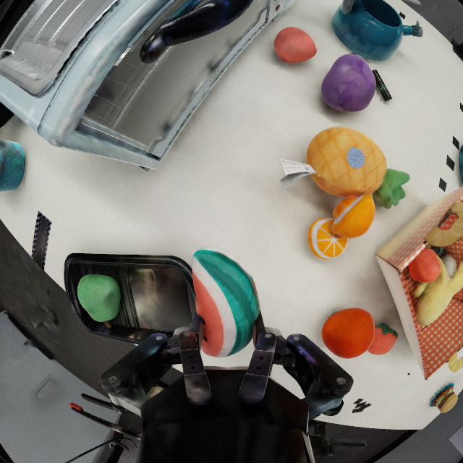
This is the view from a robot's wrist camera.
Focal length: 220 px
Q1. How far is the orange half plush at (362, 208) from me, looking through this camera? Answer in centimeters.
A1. Roughly 19.7 cm.

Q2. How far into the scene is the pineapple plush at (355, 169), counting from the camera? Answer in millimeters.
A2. Depth: 197 mm.

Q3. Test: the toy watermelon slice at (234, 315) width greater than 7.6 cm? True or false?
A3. false

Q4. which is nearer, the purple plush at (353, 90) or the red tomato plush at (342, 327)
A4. Should be the purple plush.

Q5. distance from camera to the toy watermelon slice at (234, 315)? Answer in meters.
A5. I'd estimate 0.151 m.

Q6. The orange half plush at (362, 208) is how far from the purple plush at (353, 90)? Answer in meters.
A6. The distance is about 0.146 m.

